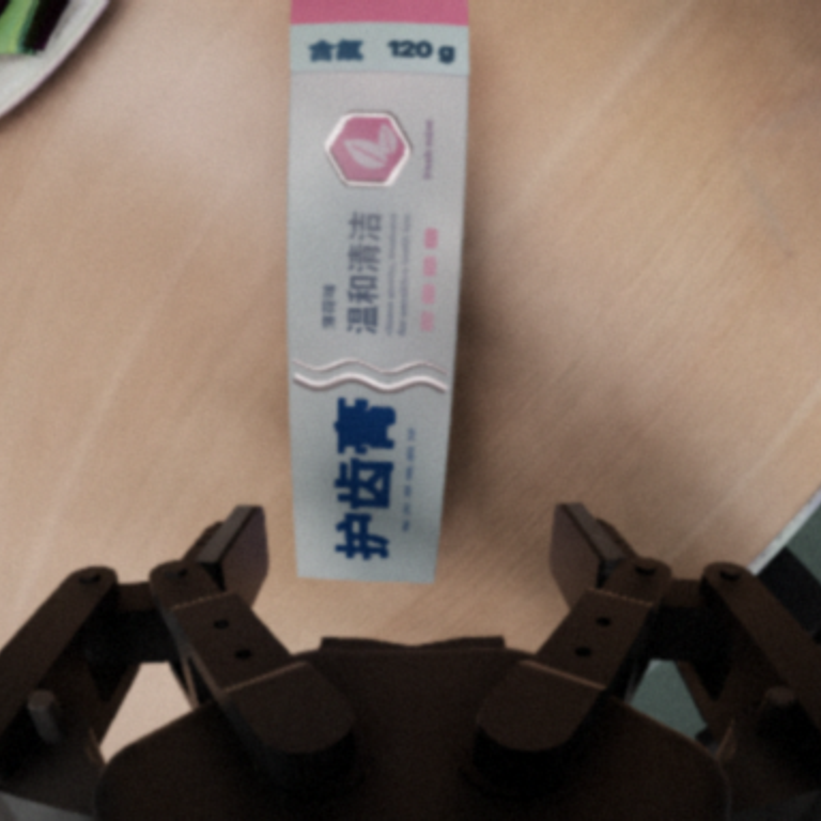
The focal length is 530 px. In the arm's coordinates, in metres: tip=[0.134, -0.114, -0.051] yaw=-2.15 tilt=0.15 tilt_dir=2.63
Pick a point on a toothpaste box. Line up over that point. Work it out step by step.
Toothpaste box: pixel (370, 400)
Going straight down, the gripper lands at: (407, 465)
Offset right in the picture: about -0.011 m
Offset up in the picture: about 0.025 m
Picture right, in the arm's axes = (cos(yaw), sin(yaw)) = (cos(-2.15), sin(-2.15)) = (-0.547, -0.837)
Picture up, in the arm's axes = (-sin(yaw), cos(yaw)) = (0.837, -0.547)
Move = offset right * picture right + offset up * picture up = -0.011 * (-0.547, -0.837) + 0.025 * (0.837, -0.547) = (0.027, -0.004) m
Target = tip + move = (0.134, -0.114) + (0.027, -0.004) = (0.161, -0.118) m
Distance to move = sqrt(0.027^2 + (-0.004)^2) = 0.027 m
Lined up to begin with (within 0.02 m)? 0.027 >= 0.02, so no
